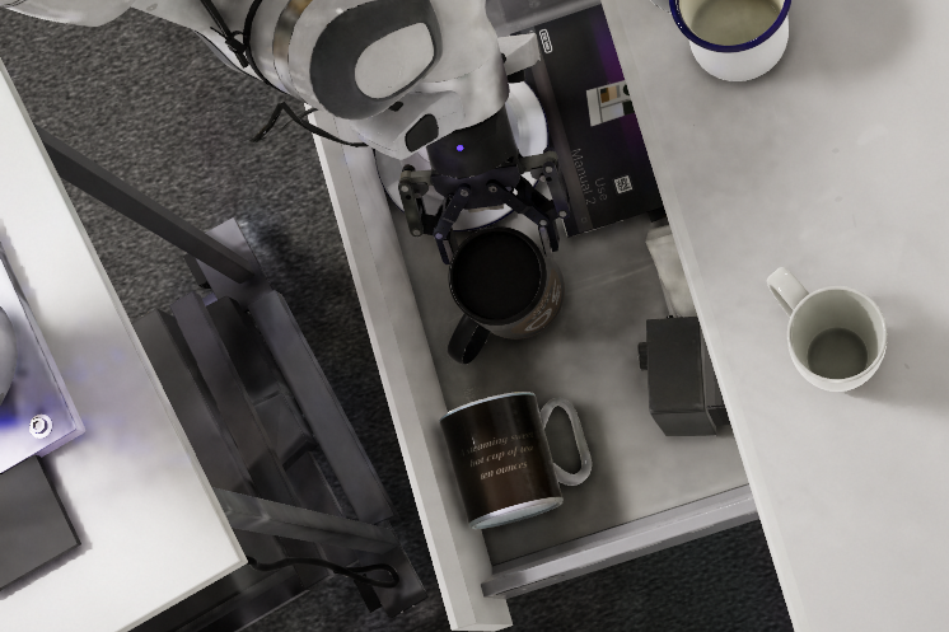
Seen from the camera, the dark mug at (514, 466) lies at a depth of four feet.
